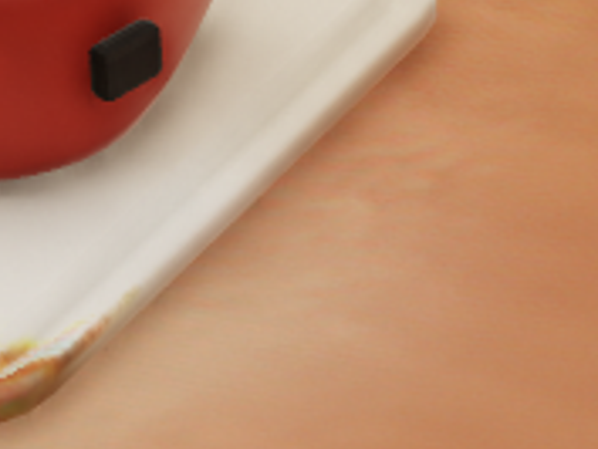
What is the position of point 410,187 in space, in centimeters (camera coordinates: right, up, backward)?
(2.2, 0.7, -124.2)

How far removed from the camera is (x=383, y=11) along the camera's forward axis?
1288mm

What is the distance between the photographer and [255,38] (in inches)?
50.21

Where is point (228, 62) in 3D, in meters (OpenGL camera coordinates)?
(-0.014, 0.033, -1.268)

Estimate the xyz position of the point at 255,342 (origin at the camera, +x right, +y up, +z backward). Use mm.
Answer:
(-8, -22, -1200)

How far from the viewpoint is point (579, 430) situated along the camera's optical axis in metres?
1.171

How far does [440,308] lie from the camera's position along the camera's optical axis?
3.958 feet

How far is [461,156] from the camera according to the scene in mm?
1250

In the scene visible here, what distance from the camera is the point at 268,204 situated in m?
1.239

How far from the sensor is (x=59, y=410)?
3.885 ft

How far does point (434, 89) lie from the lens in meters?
1.271

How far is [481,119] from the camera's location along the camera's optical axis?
1261mm
